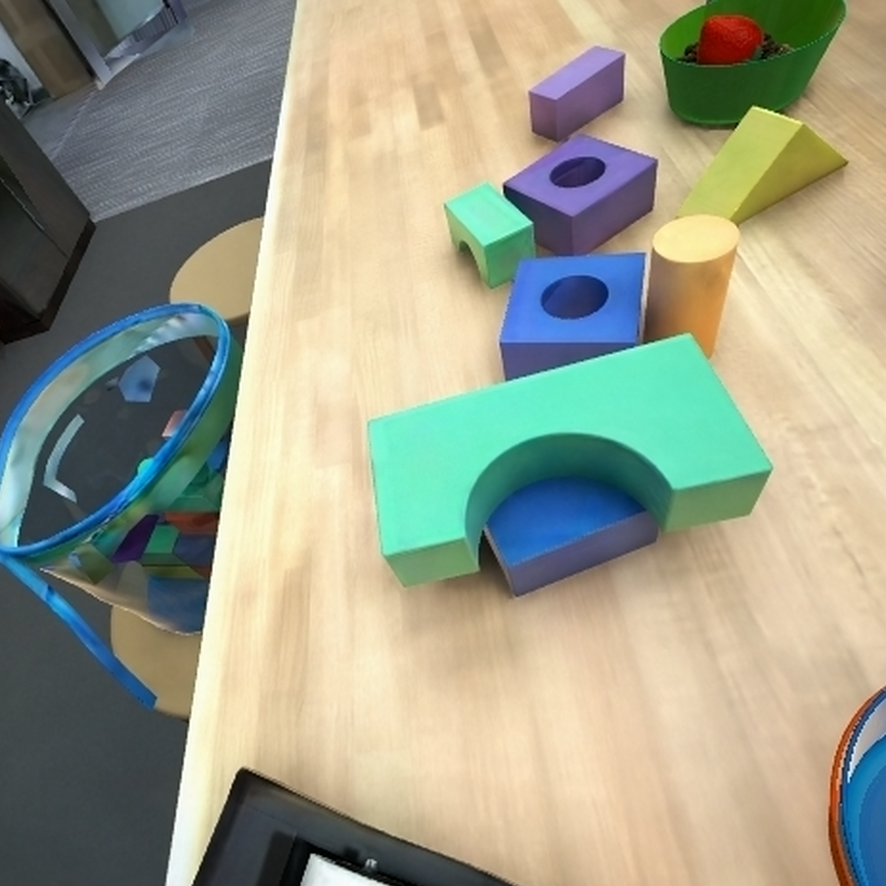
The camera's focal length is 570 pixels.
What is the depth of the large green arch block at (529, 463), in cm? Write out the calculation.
Physical span ≈ 15.1 cm
Opposite edges: (375, 496), (744, 419)
Span in pixels = √((744 - 375)² + (496 - 419)²) = 377 px
Depth = focal length × physical span / span in pixels = 570 × 15.1 / 377 = 22.8 cm
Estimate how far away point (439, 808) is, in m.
0.244
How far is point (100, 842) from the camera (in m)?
1.264
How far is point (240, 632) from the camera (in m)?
0.322
